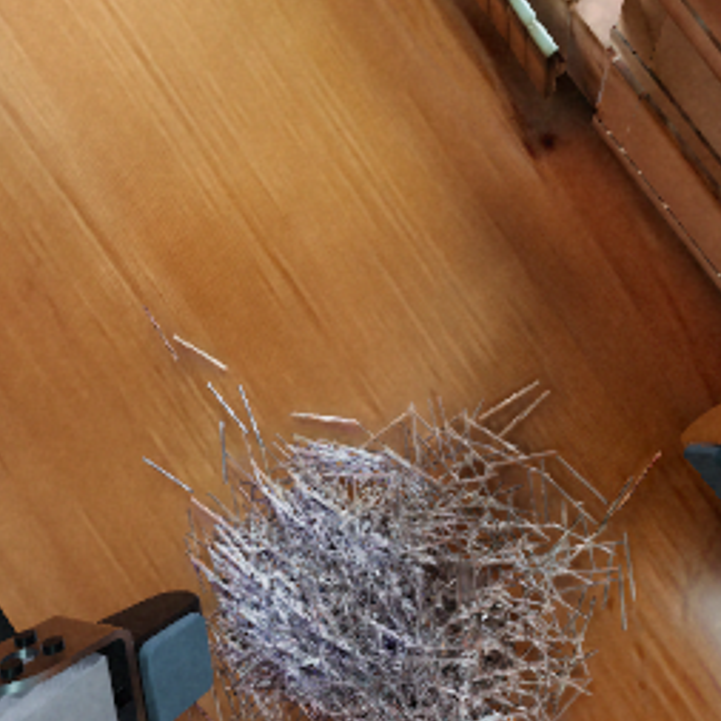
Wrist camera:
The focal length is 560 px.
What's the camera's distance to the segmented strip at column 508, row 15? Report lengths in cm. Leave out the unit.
13.9
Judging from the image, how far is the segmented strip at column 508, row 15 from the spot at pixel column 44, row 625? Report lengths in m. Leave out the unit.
0.169
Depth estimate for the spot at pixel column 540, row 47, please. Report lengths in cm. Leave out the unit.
13.1
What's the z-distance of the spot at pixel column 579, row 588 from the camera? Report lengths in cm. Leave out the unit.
13.7
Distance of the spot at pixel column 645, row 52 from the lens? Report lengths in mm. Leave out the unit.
108
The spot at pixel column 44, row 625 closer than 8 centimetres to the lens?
no
